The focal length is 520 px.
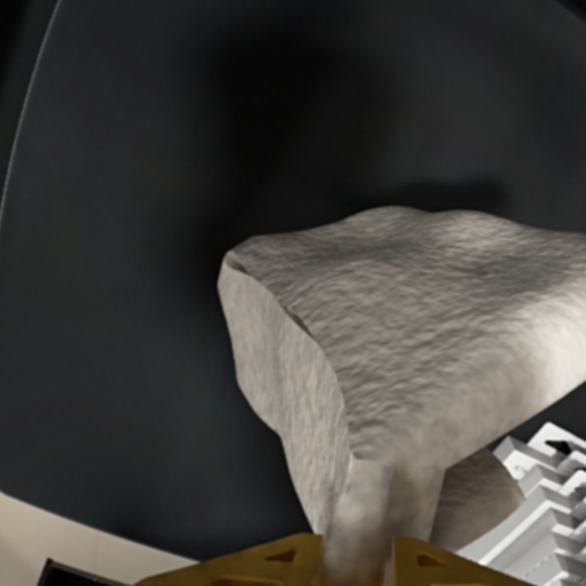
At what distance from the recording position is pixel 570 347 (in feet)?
0.31

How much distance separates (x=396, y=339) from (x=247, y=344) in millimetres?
74

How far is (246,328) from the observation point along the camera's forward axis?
0.17 m

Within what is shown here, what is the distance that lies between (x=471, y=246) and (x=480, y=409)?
0.07 meters

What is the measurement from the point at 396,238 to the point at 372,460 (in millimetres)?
102

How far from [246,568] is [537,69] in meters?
0.24

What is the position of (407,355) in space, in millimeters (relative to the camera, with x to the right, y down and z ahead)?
(22, 12, 98)

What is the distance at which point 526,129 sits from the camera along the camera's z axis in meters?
0.23

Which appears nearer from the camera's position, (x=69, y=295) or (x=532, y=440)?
(x=69, y=295)

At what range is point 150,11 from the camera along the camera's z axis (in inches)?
8.35

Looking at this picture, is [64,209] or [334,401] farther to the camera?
[64,209]

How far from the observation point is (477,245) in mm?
141

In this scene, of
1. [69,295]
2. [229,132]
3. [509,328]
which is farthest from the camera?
[69,295]

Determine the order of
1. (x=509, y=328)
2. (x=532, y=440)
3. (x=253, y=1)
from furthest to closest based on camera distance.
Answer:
(x=532, y=440) > (x=253, y=1) > (x=509, y=328)

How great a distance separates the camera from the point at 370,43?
0.22m

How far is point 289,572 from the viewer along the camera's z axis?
6.9 cm

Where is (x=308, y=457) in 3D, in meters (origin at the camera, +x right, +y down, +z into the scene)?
(0.003, 0.037, 0.113)

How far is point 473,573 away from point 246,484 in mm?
277

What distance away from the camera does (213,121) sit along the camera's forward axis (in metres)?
0.23

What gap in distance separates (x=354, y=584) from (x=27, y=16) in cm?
26.6

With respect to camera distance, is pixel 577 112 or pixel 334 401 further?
pixel 577 112

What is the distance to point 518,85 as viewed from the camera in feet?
0.72

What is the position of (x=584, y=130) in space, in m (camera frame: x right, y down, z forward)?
(0.142, -0.087, 0.224)
